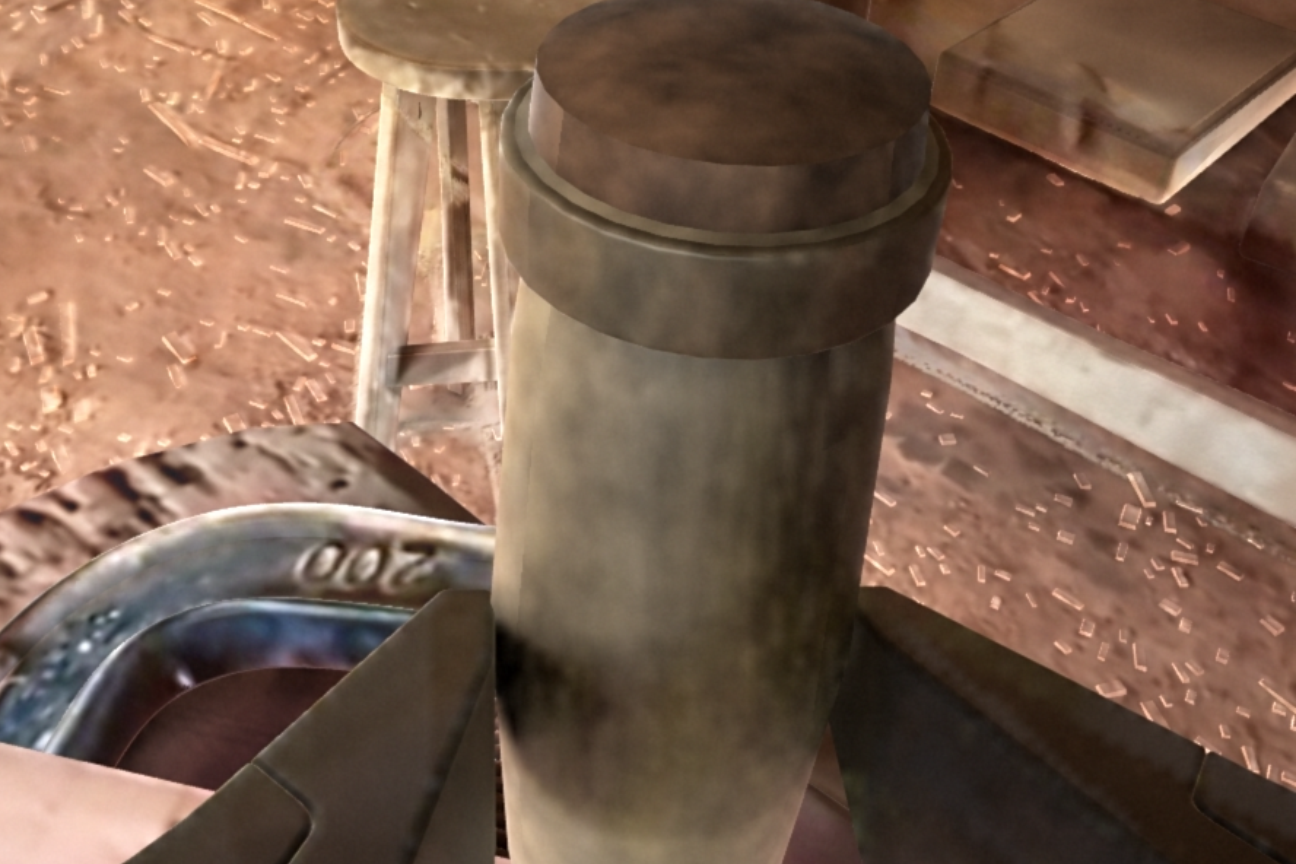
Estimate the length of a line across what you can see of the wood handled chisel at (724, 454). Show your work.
Physical span: about 2.4 cm
Edges: (502, 450), (879, 457)
Span in the image = sqrt((879 - 502)^2 + (457 - 450)^2) = 377 px
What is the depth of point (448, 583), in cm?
34.9
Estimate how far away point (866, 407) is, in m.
0.085
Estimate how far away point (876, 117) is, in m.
0.075
